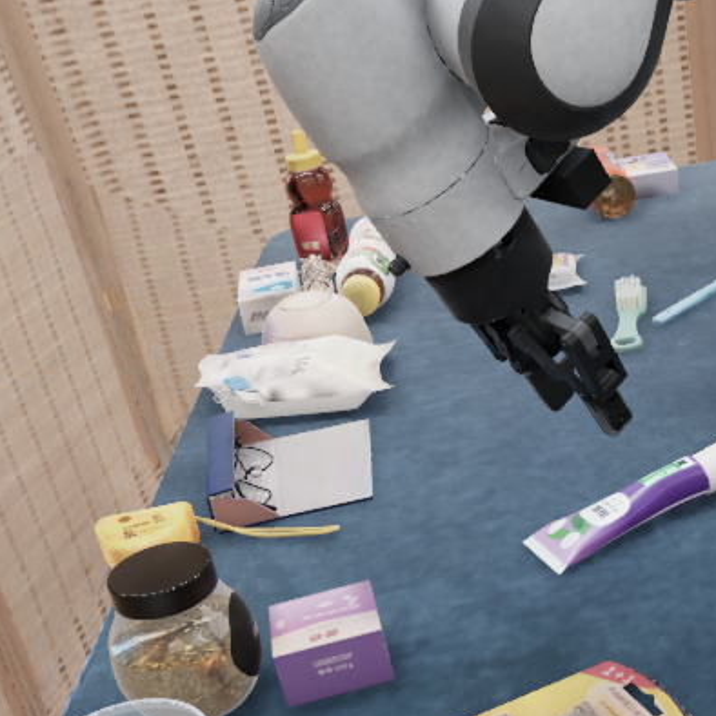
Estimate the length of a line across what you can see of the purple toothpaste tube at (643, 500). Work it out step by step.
True size ≈ 13.8 cm
Opposite edges: (538, 557), (703, 469)
Apparent size = √((703 − 538)² + (557 − 469)²) = 187 px
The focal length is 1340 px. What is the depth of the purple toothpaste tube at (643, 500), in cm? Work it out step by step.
Distance from the camera = focal length × true size ÷ apparent size = 1340 × 13.8 ÷ 187 = 98.9 cm
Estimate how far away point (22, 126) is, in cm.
191.5
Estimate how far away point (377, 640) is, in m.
0.831
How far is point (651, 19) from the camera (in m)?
0.656
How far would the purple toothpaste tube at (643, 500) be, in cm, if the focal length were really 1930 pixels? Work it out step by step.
Distance from the camera = focal length × true size ÷ apparent size = 1930 × 13.8 ÷ 187 = 142.4 cm
